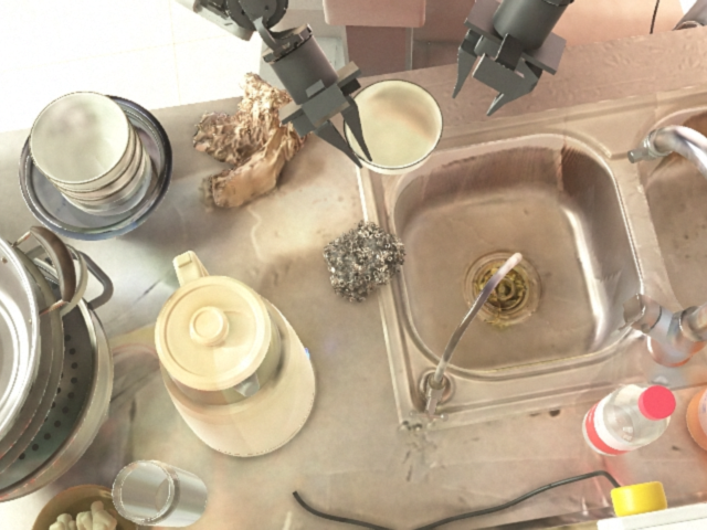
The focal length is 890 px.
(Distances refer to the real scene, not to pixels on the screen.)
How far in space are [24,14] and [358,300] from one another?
1.495m

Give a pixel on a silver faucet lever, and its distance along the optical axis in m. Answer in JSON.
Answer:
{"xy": [649, 308], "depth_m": 0.977}

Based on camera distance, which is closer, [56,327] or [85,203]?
[56,327]

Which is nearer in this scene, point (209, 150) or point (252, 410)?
point (252, 410)

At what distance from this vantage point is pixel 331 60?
1.813 m

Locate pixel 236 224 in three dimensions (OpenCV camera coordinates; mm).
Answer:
(-148, -51, 1129)

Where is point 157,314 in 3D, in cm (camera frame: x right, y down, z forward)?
(-24.2, 6.1, 109.9)

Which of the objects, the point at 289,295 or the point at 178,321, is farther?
the point at 289,295

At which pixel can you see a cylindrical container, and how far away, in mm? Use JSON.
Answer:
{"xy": [141, 485], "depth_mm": 966}

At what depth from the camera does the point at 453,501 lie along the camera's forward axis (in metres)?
1.015

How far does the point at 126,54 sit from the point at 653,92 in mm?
1369

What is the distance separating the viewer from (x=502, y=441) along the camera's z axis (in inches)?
40.65

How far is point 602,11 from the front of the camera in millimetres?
2094

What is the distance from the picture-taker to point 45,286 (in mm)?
868

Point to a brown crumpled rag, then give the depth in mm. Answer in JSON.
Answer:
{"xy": [256, 116], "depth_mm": 1123}

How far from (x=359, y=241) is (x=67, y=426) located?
1.292ft

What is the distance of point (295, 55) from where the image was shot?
94.6cm

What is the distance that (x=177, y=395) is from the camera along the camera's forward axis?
898 mm

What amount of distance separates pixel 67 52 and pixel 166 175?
1.218 m

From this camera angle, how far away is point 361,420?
1.048m

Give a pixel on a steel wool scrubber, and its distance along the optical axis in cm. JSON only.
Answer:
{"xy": [354, 257], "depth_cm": 107.1}

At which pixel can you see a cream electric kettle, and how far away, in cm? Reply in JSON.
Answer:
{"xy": [251, 398], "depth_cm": 88.4}
